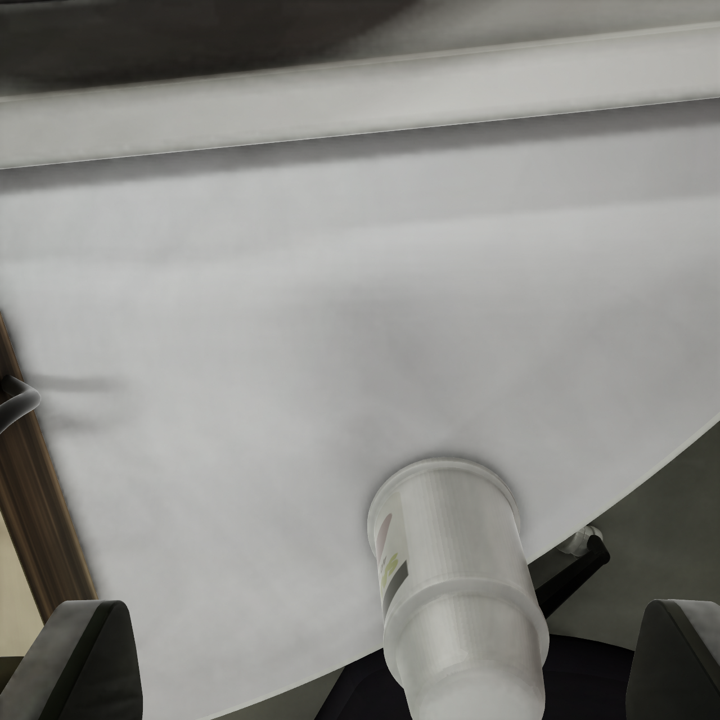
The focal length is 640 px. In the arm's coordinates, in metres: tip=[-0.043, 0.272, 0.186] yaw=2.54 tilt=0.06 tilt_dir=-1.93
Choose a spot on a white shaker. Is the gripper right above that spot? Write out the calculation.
White shaker: pixel (442, 536)
Where the gripper would land: (375, 363)
Gap right in the image: about 0.017 m
Gap up in the image: about -0.033 m
Image right, in the arm's axes = (cos(yaw), sin(yaw)) = (cos(2.54), sin(2.54)) = (-0.824, 0.566)
Image up, in the arm's axes = (-sin(yaw), cos(yaw)) = (-0.566, -0.824)
Move = gap right * image right + gap up * image up = 0.017 * (-0.824, 0.566) + (-0.033) * (-0.566, -0.824) = (0.005, 0.037) m
New position = tip + move = (-0.043, 0.272) + (0.005, 0.037) = (-0.038, 0.309) m
Distance to move = sqrt(0.005^2 + 0.037^2) = 0.037 m
Lined up (within 0.02 m)? 0.037 >= 0.02, so no
